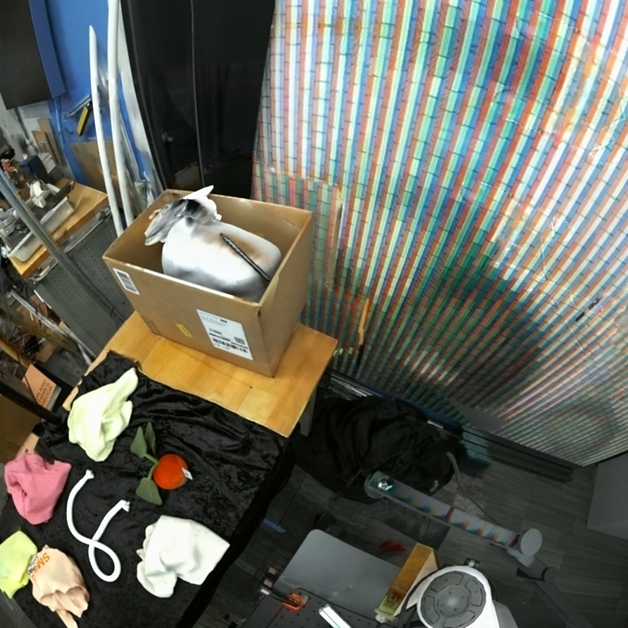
Is the surface at 139,388 less than 1000 mm out from the lens? -> Yes.
Is the pink cloth at 43,492 less than 280 mm out from the lens? -> No.
Is the white rope at 122,504 less than 200 mm out from the lens? -> No.
Is the surface at 340,453 less than 900 mm out from the lens? -> No.
Is the peach cloth at 73,574 less than 200 mm out from the lens? -> No.
Is the orange plushie at 167,473 less than 720 mm out from the lens? -> Yes.
